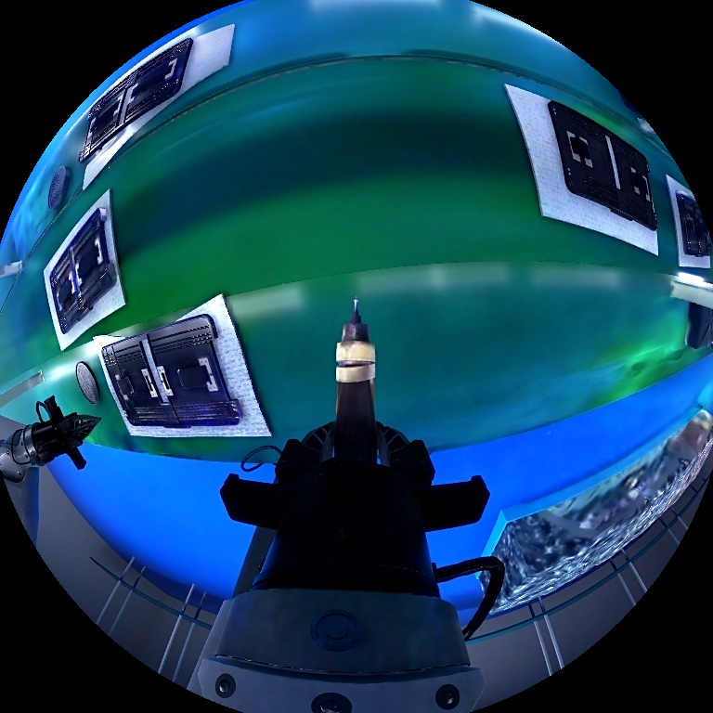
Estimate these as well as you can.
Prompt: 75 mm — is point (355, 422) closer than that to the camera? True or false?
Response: false

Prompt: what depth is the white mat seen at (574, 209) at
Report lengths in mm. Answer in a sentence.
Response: I'd estimate 223 mm.

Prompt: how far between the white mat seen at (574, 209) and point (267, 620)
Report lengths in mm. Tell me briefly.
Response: Close to 458 mm.

